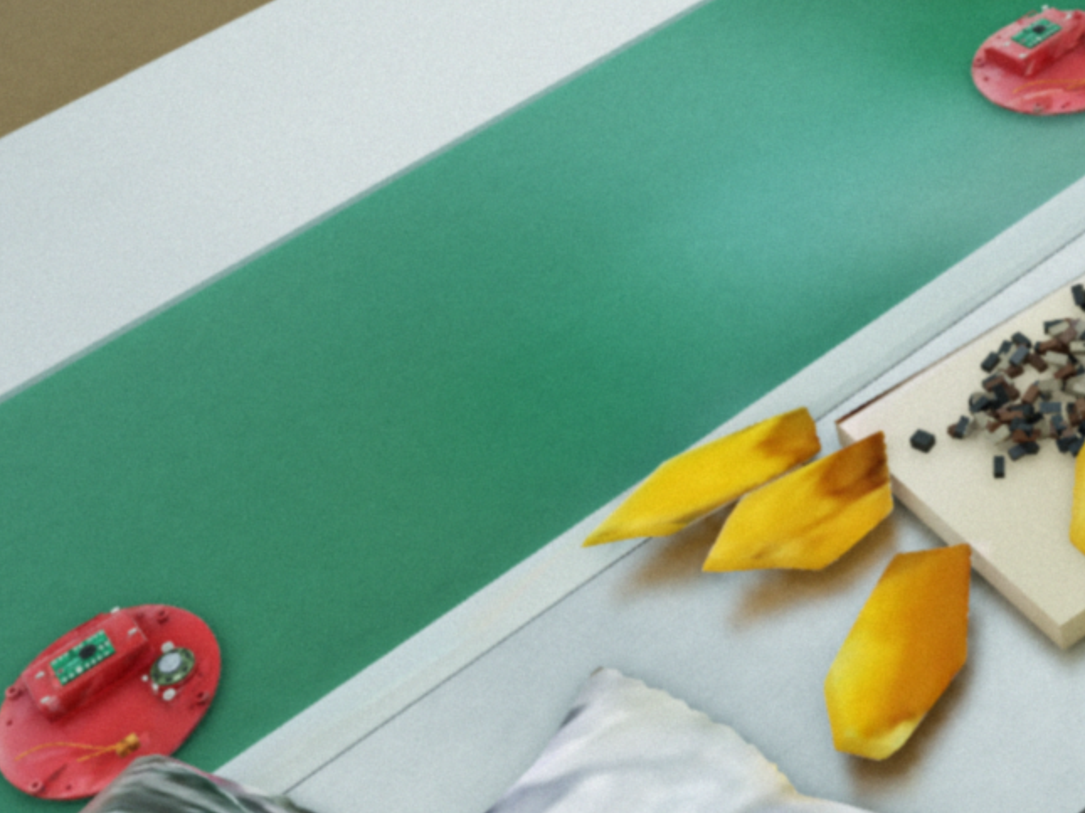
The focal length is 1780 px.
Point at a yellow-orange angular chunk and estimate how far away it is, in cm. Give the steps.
Position in the image: (786, 514)
Opposite edges: (701, 571), (889, 480)
Apparent size = sqrt((889 - 701)^2 + (571 - 480)^2) = 209 px
True size: about 11.5 cm
Distance from the camera = focal length * true size / apparent size = 1780 * 11.5 / 209 = 97.9 cm
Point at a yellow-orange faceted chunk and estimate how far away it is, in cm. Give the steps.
Position in the image: (880, 669)
Opposite edges: (856, 620), (954, 676)
Apparent size = sqrt((954 - 856)^2 + (676 - 620)^2) = 113 px
True size: about 5.7 cm
Distance from the camera = focal length * true size / apparent size = 1780 * 5.7 / 113 = 89.8 cm
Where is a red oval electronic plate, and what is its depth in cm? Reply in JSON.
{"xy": [89, 696], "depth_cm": 99.1}
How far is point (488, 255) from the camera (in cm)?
124.4
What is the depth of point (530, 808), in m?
0.854
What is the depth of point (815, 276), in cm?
116.5
